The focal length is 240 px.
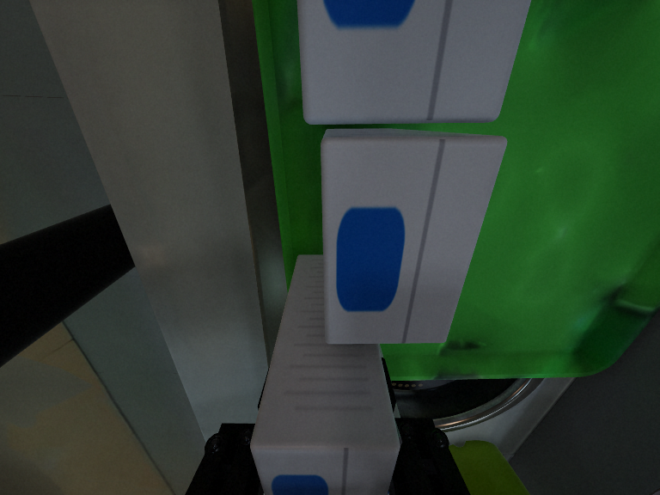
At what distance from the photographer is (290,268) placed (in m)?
0.167

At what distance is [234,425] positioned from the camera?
0.286 feet

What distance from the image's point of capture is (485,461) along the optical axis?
0.290 m

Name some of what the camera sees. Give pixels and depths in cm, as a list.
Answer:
- milk carton (377,244): 6.1 cm

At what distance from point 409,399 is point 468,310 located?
19.2 centimetres

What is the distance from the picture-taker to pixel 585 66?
128 mm

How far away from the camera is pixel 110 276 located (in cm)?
41.5

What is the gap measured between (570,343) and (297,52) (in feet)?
1.080

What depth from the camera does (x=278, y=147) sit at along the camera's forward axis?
0.430 feet

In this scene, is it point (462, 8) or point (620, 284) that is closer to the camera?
point (462, 8)

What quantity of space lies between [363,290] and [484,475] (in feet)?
1.219

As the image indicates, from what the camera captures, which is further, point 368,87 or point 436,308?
point 436,308

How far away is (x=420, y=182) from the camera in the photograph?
53 millimetres

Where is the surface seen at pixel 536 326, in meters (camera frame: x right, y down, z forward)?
(0.189, 0.073, 0.217)

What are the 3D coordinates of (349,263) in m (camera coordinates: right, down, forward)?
(0.005, 0.004, 0.063)

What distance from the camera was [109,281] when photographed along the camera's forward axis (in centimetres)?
42.0

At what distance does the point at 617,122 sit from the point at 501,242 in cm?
9.0

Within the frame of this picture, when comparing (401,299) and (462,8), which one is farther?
(401,299)
